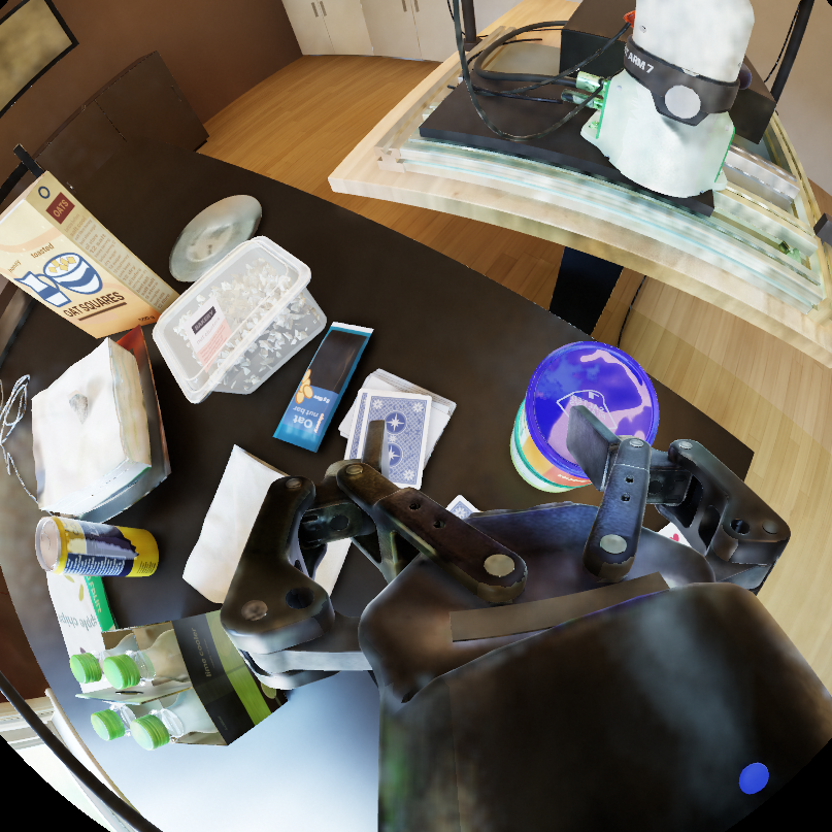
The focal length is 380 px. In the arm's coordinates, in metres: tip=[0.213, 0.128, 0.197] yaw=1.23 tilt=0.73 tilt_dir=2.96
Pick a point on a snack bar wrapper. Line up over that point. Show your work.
Snack bar wrapper: pixel (333, 357)
Spot straight below the gripper: (477, 473)
Offset right in the picture ≈ -0.130 m
Offset up in the picture ≈ 0.124 m
Picture right, in the arm's axes = (cos(yaw), sin(yaw)) = (cos(1.23), sin(1.23)) = (0.334, 0.942)
Picture up, in the arm's axes = (-sin(yaw), cos(yaw)) = (-0.942, 0.334)
Move = offset right × picture right + offset up × picture up = -0.130 × (0.334, 0.942) + 0.124 × (-0.942, 0.334) = (-0.160, -0.081) m
Goal = tip + move = (0.213, 0.128) + (-0.160, -0.081) = (0.053, 0.047) m
Length of the move = √((-0.160)² + (-0.081)²) = 0.179 m
Lined up to begin with (within 0.02 m)? 0.179 ≥ 0.02, so no
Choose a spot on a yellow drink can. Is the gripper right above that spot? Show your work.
Yellow drink can: pixel (99, 552)
Spot straight below the gripper: (477, 473)
Offset right in the picture ≈ -0.358 m
Offset up in the picture ≈ -0.088 m
Picture right, in the arm's axes = (cos(yaw), sin(yaw)) = (cos(1.23), sin(1.23)) = (0.334, 0.942)
Picture up, in the arm's axes = (-sin(yaw), cos(yaw)) = (-0.942, 0.334)
Move = offset right × picture right + offset up × picture up = -0.358 × (0.334, 0.942) + (-0.088) × (-0.942, 0.334) = (-0.037, -0.367) m
Goal = tip + move = (0.213, 0.128) + (-0.037, -0.367) = (0.176, -0.239) m
Length of the move = √((-0.037)² + (-0.367)²) = 0.369 m
Lined up (within 0.02 m)? 0.369 ≥ 0.02, so no
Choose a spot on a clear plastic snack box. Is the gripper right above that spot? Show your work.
Clear plastic snack box: pixel (224, 307)
Spot straight below the gripper: (477, 473)
Offset right in the picture ≈ -0.235 m
Offset up in the picture ≈ 0.169 m
Picture right, in the arm's axes = (cos(yaw), sin(yaw)) = (cos(1.23), sin(1.23)) = (0.334, 0.942)
Picture up, in the arm's axes = (-sin(yaw), cos(yaw)) = (-0.942, 0.334)
Move = offset right × picture right + offset up × picture up = -0.235 × (0.334, 0.942) + 0.169 × (-0.942, 0.334) = (-0.238, -0.165) m
Goal = tip + move = (0.213, 0.128) + (-0.238, -0.165) = (-0.025, -0.037) m
Length of the move = √((-0.238)² + (-0.165)²) = 0.290 m
Lined up (within 0.02 m)? 0.290 ≥ 0.02, so no
